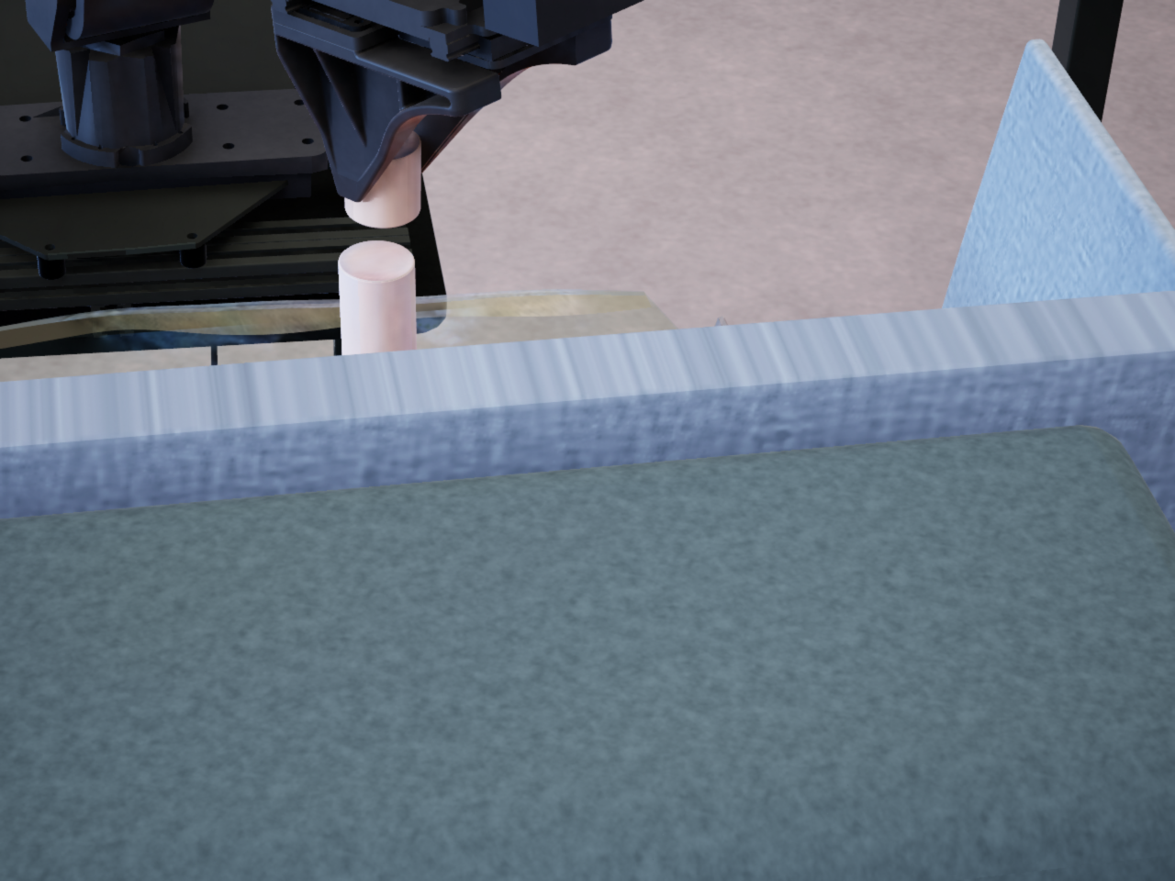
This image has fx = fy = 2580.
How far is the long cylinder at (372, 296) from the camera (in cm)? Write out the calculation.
Real span ≈ 3.0 cm
Opposite edges: (339, 298), (415, 295)
Span in the image = √((415 - 339)² + (298 - 295)²) = 76 px
Depth = focal length × real span / span in the image = 2580 × 3.0 / 76 = 101.8 cm
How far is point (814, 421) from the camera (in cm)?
69.5
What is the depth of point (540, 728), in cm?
59.3
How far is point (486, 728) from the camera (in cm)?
59.2
